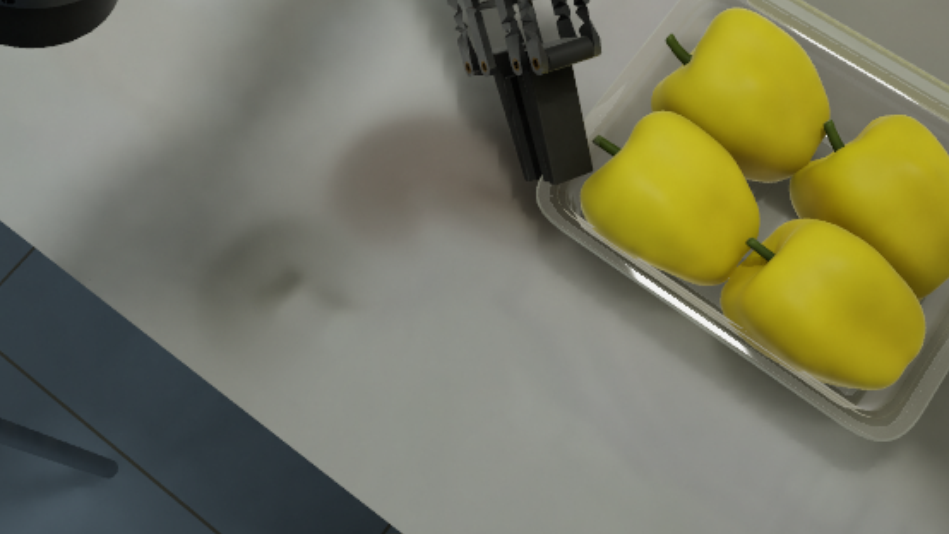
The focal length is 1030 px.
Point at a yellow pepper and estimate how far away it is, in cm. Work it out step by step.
Location: (816, 296)
Edges: (752, 252), (912, 359)
Size in pixels = sqrt((912 - 752)^2 + (359 - 252)^2) = 192 px
True size ≈ 8.8 cm
Distance from the camera = focal length * true size / size in pixels = 1030 * 8.8 / 192 = 47.2 cm
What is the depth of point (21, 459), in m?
1.248
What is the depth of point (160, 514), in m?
1.216
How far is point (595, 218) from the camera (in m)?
0.501
